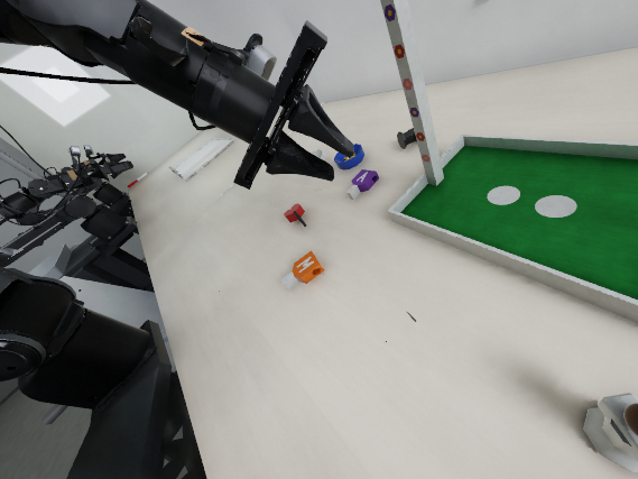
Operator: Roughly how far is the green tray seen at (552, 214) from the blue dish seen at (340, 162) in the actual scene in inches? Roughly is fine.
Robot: That's roughly 13 inches.
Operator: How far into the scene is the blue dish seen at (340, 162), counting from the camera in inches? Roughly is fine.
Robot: Maybe 19 inches.
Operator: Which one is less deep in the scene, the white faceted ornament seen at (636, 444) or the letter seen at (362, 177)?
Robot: The white faceted ornament is in front.
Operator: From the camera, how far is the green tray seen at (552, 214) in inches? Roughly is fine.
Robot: The camera is 9 inches from the green tray seen at (552, 214).
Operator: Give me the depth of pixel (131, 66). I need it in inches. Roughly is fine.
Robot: Depth: 7 inches.
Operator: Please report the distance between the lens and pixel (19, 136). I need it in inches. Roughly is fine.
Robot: 54 inches, roughly.
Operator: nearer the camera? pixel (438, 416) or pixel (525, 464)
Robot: Should be pixel (525, 464).
